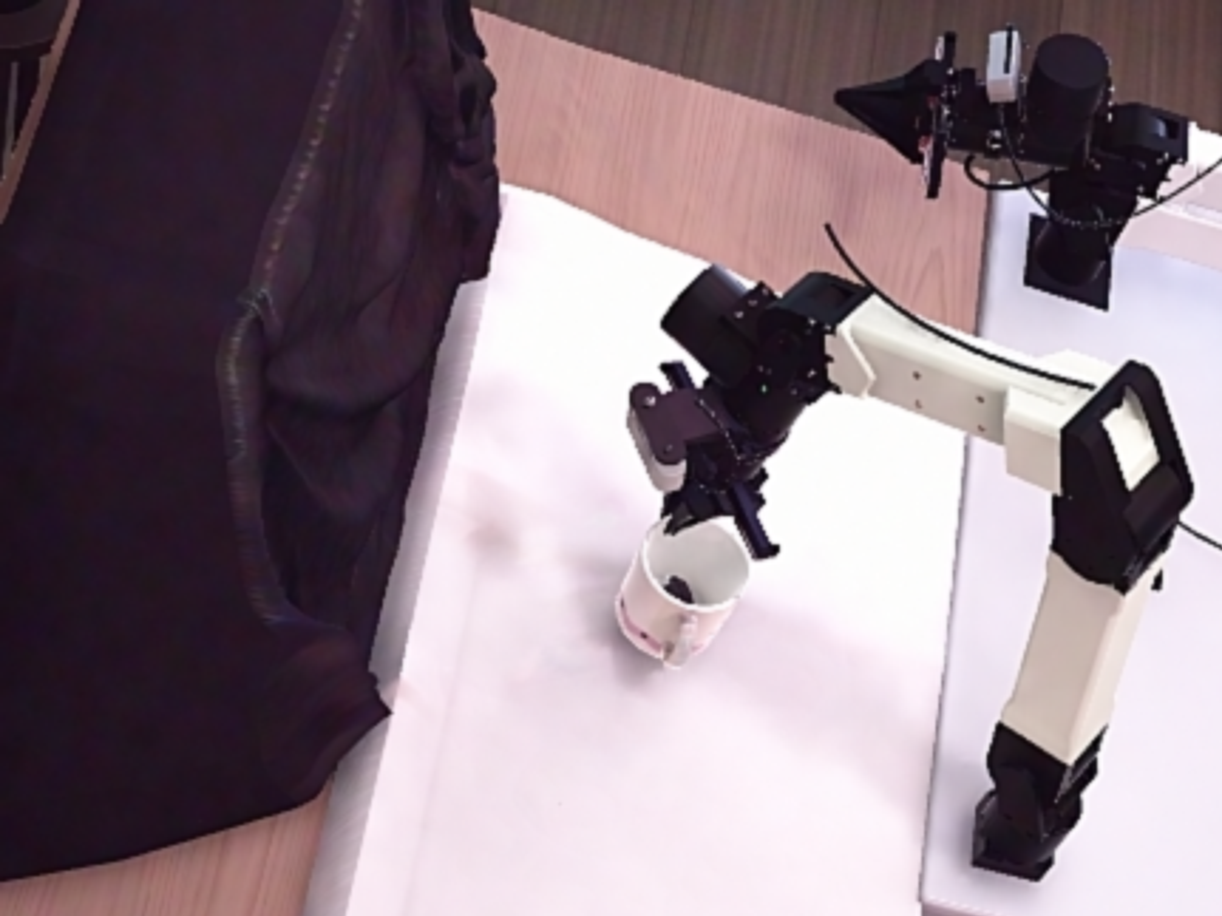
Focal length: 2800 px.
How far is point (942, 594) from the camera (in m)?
2.23
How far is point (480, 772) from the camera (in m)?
2.01
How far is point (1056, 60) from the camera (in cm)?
226.2
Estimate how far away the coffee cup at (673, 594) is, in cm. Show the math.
True span: about 11.1 cm
Endpoints: (638, 648), (720, 525)
Apparent span = sqrt((720 - 638)^2 + (648 - 525)^2) = 148 px
Distance = focal length * true span / apparent span = 2800 * 11.1 / 148 = 210.0 cm
